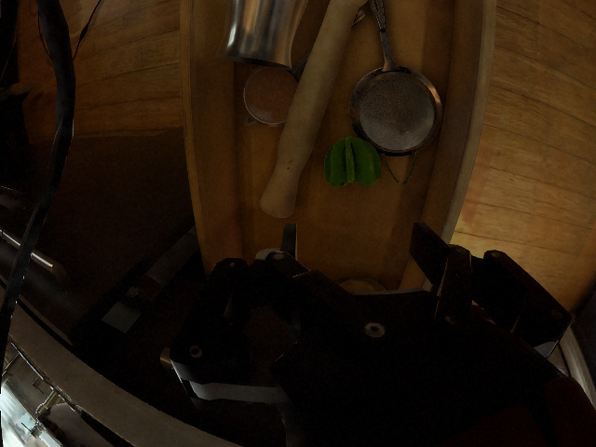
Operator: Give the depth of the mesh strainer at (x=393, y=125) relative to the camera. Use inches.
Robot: 8.5 inches.
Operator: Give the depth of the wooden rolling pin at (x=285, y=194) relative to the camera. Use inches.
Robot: 12.2 inches.
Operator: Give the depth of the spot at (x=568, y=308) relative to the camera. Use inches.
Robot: 36.6 inches.
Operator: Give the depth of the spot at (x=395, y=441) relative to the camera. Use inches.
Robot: 1.2 inches.
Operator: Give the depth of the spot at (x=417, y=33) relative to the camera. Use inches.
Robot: 8.6 inches.
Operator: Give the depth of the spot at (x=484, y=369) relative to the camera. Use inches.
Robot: 1.4 inches.
